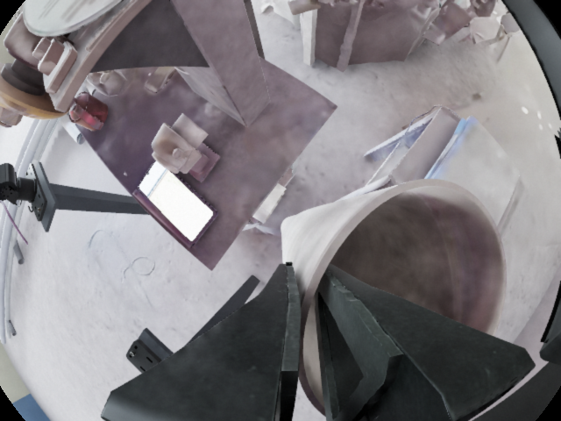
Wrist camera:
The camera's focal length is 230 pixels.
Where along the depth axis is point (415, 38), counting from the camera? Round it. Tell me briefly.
Approximately 90 centimetres.

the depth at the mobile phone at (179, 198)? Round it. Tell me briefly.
Around 38 centimetres.

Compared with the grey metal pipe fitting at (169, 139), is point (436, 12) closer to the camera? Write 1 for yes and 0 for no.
0

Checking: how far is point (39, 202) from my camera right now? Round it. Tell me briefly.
Maybe 36 centimetres.

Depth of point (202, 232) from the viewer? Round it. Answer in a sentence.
The depth is 38 centimetres.

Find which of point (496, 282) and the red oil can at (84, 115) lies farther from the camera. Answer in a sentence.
The red oil can at (84, 115) is more distant.

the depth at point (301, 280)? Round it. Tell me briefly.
Around 8 centimetres.

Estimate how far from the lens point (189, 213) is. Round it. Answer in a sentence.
That's 38 centimetres.

